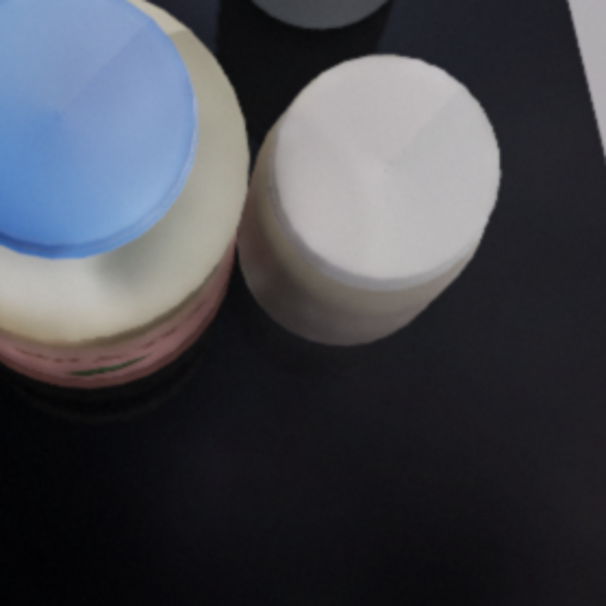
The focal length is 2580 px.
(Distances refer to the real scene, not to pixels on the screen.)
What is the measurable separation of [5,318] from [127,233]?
4.1cm

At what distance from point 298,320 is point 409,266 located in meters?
0.079

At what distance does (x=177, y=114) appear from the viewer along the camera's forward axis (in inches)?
16.76

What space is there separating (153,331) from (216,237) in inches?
1.74

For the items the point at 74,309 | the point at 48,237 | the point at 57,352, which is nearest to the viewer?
the point at 48,237

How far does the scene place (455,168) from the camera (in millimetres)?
478

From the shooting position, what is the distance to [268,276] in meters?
0.530

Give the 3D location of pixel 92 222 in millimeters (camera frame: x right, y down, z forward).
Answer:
(-34, -13, 423)

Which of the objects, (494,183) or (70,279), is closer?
(70,279)

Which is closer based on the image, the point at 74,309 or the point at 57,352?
the point at 74,309

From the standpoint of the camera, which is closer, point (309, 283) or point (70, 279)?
point (70, 279)

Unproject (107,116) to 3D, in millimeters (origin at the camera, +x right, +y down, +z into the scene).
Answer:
(-32, -31, 425)

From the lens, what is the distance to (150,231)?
1.445ft

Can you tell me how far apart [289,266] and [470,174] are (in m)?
0.044

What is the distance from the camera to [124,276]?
0.447 meters

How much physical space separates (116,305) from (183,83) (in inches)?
1.87

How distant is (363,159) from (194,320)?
68mm

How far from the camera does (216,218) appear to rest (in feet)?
1.496

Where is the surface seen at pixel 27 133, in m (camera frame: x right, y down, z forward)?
(-0.045, -0.028, 0.424)

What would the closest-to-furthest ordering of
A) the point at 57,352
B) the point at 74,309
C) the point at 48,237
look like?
the point at 48,237 → the point at 74,309 → the point at 57,352

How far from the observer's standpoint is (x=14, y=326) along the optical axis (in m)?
0.462

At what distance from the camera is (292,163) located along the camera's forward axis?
0.476 meters

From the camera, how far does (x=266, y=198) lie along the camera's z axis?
49.9 centimetres
